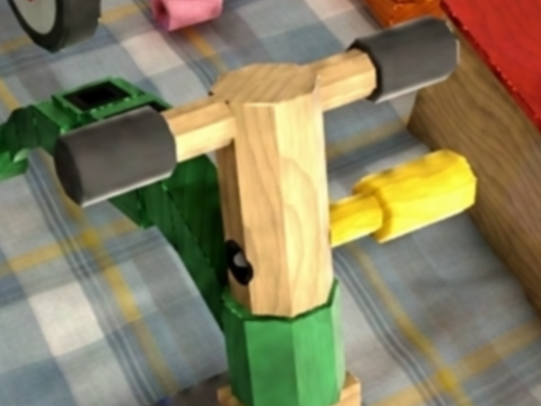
| the handlebar at (141,144) depth (from camera) | 22.1cm |
| the handlebar at (141,144) to the spot at pixel (165,48) dist | 28.1cm |
| nearer of the spot at pixel (228,228) and the spot at pixel (496,342) | The spot at pixel (228,228) |
| the spot at pixel (152,261) compared to the spot at pixel (293,405), nearer | The spot at pixel (293,405) |
| camera-nearest of the spot at pixel (522,19) and the spot at pixel (165,48) | The spot at pixel (522,19) |
